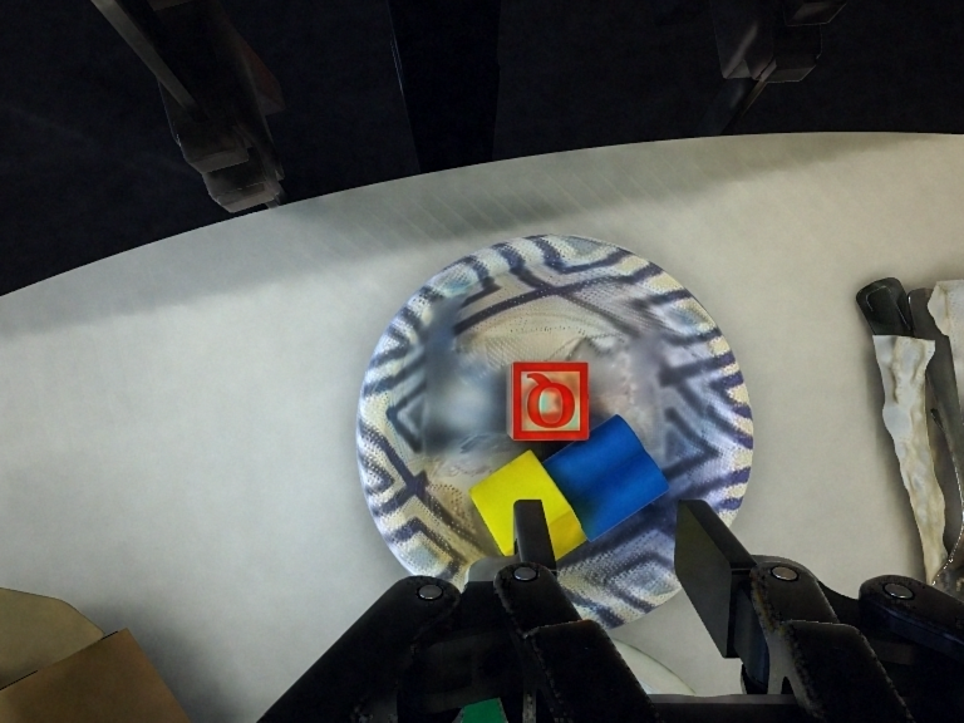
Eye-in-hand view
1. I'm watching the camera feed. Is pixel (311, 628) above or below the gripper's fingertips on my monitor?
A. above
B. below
B
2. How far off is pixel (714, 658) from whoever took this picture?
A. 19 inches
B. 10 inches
B
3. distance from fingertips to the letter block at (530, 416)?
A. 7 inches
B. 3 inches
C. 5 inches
B
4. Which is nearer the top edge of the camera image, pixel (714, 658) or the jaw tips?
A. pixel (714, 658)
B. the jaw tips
B
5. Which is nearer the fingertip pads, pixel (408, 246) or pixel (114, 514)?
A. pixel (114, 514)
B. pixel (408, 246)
B
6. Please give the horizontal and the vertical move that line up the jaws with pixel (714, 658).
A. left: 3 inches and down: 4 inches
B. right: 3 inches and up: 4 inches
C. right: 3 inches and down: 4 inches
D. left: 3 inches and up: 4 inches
C
